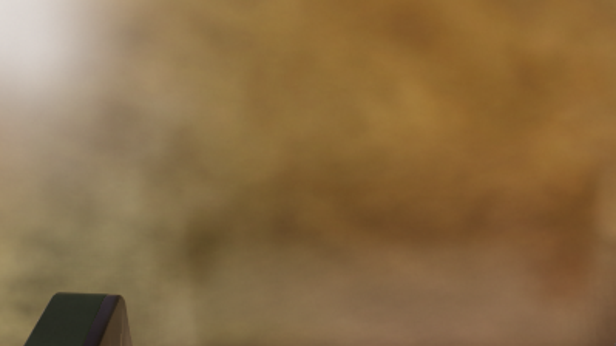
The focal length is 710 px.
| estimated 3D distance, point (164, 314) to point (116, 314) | 2.3 centimetres. |
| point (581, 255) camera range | 8.9 centimetres. |
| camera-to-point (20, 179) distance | 9.0 centimetres. |
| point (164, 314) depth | 9.7 centimetres. |
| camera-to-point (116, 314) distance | 7.5 centimetres. |
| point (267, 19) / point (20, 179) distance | 3.8 centimetres. |
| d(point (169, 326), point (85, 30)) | 4.1 centimetres. |
